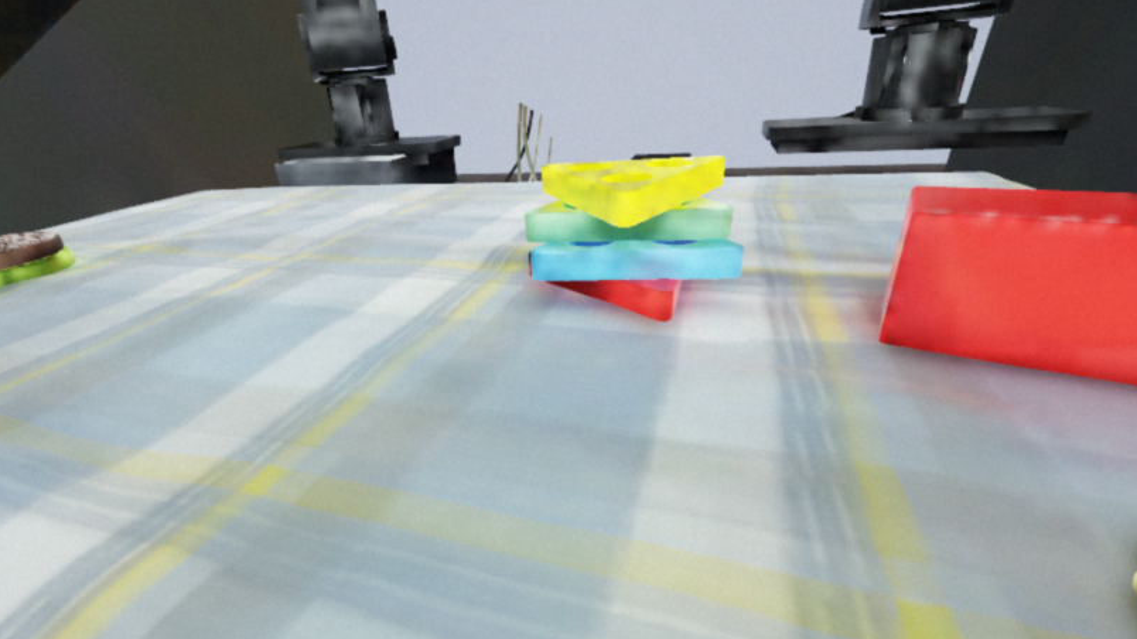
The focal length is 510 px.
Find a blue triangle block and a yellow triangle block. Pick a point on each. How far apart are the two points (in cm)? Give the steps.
Blue triangle block: pixel (707, 260), depth ≈ 12.5 cm
Yellow triangle block: pixel (649, 192), depth ≈ 11.7 cm
Offset across the image ≈ 2.2 cm
Depth offset = 12.5 - 11.7 = 0.8 cm
Total distance = sqrt(offset across the image^2 + depth offset^2) = sqrt(2.2^2 + 0.8^2) = 2.3 cm
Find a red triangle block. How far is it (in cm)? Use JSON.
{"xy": [646, 300], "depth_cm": 12.7}
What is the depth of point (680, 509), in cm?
7.1
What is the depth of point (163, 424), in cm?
10.2
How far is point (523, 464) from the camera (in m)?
0.08
